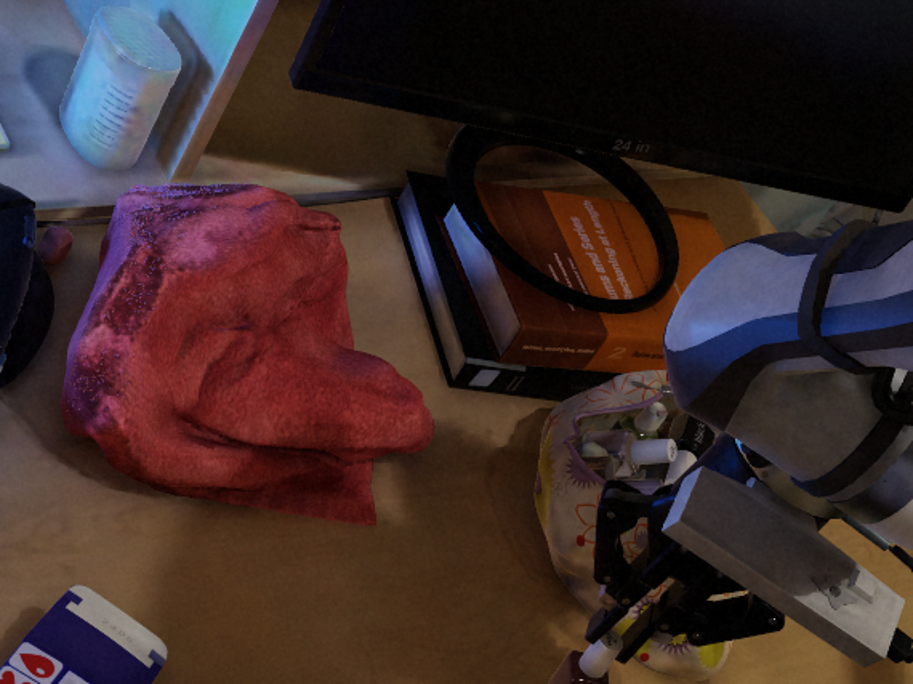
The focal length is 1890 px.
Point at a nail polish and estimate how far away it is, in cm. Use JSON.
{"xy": [647, 454], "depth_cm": 132.2}
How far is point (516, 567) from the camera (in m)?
1.299
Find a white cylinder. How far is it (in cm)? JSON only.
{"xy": [101, 130], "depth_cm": 134.8}
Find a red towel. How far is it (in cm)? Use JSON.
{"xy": [258, 364], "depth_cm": 120.3}
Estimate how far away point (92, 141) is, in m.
1.358
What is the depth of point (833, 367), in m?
0.807
